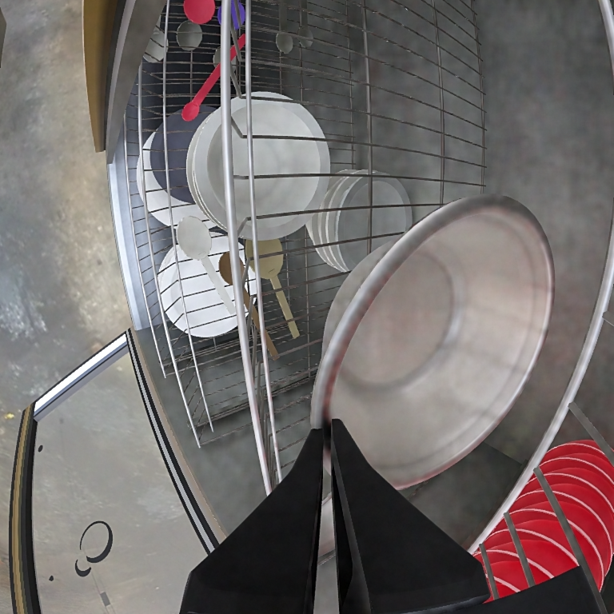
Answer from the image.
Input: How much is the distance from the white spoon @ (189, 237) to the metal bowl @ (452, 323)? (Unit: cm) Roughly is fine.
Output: Estimated: 36 centimeters.
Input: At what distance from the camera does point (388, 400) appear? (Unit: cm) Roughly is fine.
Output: The camera is 18 centimeters from point (388, 400).
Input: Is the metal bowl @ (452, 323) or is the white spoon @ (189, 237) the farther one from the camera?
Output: The white spoon is more distant.
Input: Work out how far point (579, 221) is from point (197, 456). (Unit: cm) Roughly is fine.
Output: 64 centimeters
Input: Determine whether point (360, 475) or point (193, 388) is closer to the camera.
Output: It looks like point (360, 475) is nearer.
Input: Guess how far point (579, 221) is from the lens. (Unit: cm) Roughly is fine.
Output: It's roughly 27 centimeters from the lens.
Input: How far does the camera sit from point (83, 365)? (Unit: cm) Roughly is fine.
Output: Looks like 84 centimeters.
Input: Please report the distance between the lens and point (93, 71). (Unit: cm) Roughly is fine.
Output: I'd say 21 centimeters.
